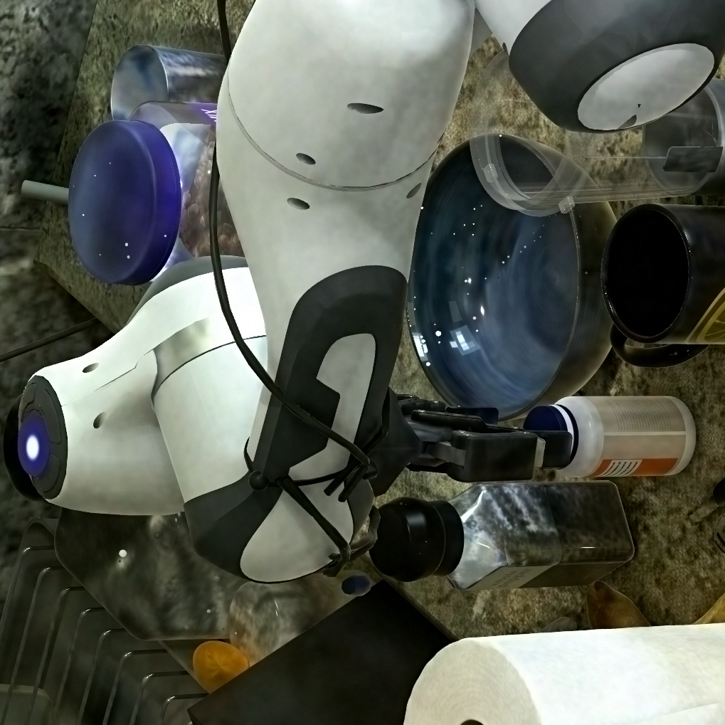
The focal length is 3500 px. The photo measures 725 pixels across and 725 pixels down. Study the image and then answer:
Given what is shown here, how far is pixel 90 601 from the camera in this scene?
2964 millimetres

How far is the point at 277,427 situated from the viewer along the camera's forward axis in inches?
69.95

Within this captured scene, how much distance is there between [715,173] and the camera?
2137mm

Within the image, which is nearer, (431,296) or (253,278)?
(253,278)

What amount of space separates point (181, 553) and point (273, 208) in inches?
40.89

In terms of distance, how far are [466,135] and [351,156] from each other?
0.732 m

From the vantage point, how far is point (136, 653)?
2801 millimetres

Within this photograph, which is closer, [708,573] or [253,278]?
[253,278]

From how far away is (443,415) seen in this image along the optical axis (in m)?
2.071

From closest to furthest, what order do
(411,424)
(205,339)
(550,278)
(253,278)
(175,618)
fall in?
(253,278)
(205,339)
(411,424)
(550,278)
(175,618)

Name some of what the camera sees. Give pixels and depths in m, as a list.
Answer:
- clear bottle (543, 543): 2.191 m

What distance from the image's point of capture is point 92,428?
1906mm

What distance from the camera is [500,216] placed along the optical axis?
232.5 cm

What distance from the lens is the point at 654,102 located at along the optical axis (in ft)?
5.194

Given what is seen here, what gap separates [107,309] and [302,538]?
0.925 metres

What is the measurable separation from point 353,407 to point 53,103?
3.455ft

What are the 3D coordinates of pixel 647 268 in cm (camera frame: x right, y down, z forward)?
(17.3, -5.7, 213.1)

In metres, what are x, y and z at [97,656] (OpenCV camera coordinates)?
(-0.214, 0.237, 2.828)
